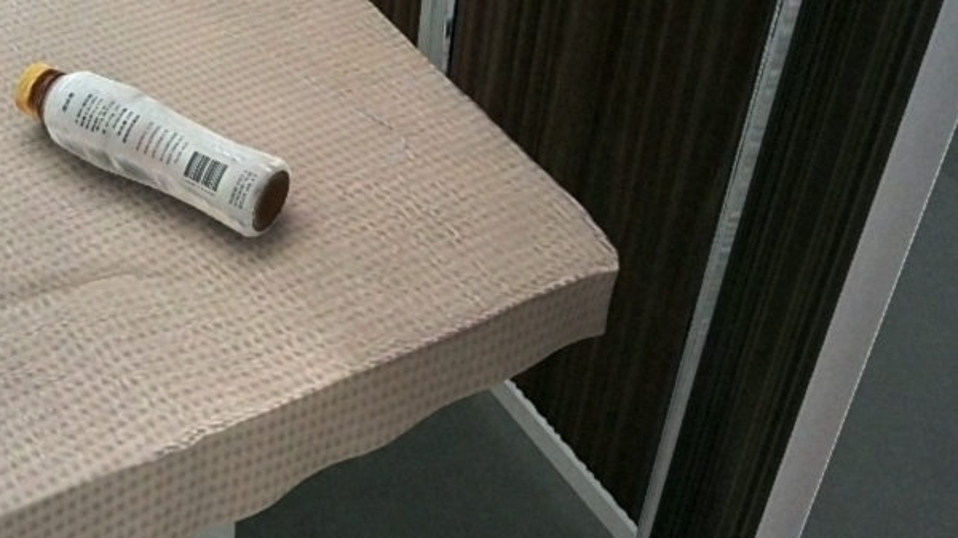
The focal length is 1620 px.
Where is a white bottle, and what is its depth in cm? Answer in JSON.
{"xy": [154, 149], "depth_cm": 115.9}
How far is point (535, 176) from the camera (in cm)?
124.4
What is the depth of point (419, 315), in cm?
111.9
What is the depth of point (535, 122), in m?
1.68
